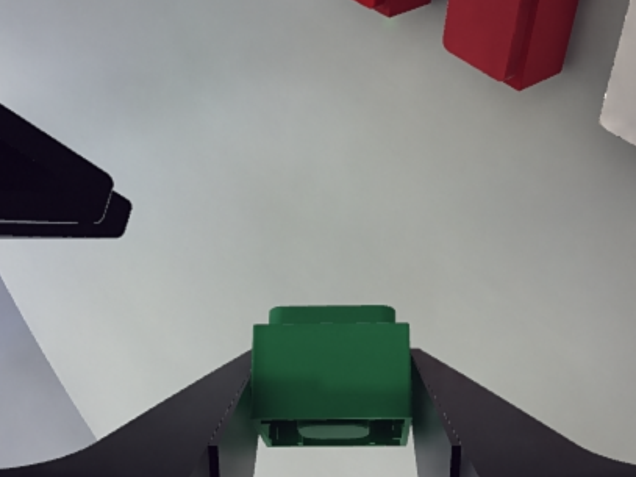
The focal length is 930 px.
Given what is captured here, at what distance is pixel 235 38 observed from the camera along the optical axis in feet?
1.40

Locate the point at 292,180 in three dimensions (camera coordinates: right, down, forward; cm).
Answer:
(-1.2, -2.7, 43.7)

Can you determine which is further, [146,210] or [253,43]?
[146,210]

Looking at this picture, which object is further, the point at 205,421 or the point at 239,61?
the point at 239,61

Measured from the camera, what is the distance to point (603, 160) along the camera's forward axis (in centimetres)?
28.2

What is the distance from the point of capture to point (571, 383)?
335 millimetres

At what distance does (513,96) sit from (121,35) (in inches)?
11.51

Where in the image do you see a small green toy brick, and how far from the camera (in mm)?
[352, 366], 182 mm

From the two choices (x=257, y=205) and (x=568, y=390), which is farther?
(x=257, y=205)

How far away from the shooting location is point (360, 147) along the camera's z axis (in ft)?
1.25

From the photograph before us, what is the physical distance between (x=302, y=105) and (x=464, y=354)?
0.419ft

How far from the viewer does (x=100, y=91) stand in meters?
0.58

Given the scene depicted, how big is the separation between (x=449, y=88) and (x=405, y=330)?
0.16 m

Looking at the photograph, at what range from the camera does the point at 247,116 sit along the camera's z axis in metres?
0.45

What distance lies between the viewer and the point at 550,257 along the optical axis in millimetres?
317

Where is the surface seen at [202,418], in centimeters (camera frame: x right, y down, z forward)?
(-1.9, 3.0, 15.5)

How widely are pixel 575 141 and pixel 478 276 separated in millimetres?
81

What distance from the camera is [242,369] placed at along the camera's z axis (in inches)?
7.29
